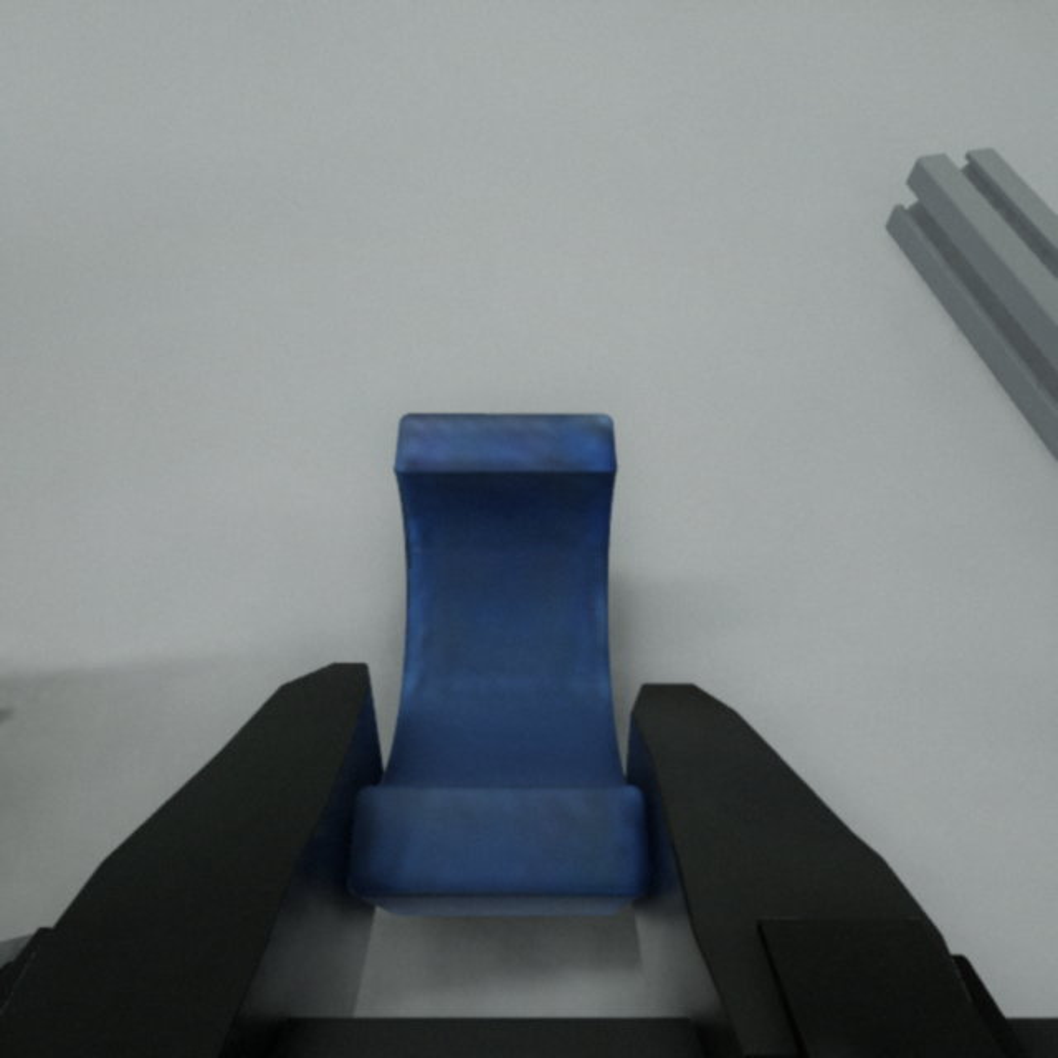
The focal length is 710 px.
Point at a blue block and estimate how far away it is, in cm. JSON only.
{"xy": [508, 508], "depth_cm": 9.8}
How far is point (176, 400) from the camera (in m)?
0.159
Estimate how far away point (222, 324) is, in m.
0.172
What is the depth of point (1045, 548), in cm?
13.8
